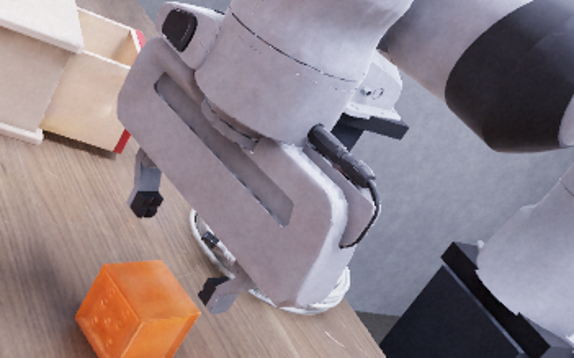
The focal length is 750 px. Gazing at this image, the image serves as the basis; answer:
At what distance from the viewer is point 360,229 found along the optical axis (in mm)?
404

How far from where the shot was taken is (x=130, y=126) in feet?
1.653

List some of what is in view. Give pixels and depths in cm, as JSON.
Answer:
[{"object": "wooden box", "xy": [18, 67], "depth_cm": 63.9}, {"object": "orange block", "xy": [134, 299], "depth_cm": 48.8}]

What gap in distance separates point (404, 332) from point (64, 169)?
1.686 ft

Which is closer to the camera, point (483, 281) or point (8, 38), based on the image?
point (8, 38)

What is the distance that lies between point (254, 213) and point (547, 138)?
0.522ft

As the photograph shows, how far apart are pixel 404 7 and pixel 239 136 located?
0.113 metres

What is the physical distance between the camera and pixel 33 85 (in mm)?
653

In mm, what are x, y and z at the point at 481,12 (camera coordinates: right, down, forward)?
(100, -88, 411)

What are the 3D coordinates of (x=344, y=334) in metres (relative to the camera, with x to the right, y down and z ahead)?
(0.050, 0.141, 0.702)

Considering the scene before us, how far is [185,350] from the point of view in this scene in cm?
56.0

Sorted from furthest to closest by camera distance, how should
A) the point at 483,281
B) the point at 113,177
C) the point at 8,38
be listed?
the point at 483,281 > the point at 113,177 > the point at 8,38

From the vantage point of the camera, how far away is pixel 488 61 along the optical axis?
0.404m

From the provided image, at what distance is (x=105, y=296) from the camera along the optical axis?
0.503 m

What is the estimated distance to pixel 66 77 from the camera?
67.0cm

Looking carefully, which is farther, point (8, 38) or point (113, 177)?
point (113, 177)

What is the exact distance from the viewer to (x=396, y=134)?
1.319 metres

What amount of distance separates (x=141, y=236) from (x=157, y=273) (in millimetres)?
133
